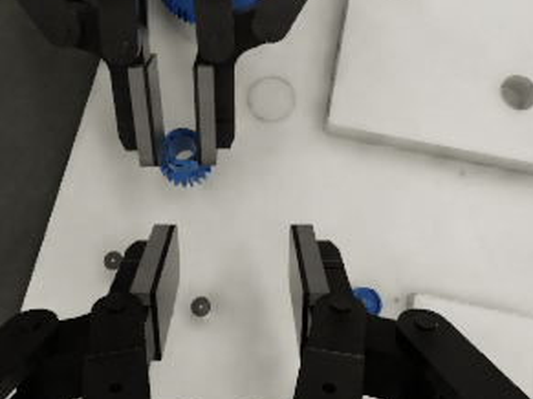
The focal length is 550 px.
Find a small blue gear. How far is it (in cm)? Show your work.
Pixel: (184, 143)
Edges: (170, 132), (192, 186)
Apparent size = sqrt((192 - 170)^2 + (186 - 132)^2) = 58 px
True size ≈ 2.4 cm
Depth = focal length * true size / apparent size = 550 * 2.4 / 58 = 22.8 cm
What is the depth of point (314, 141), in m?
0.254
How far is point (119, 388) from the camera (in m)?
0.101
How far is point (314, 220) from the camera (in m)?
0.243
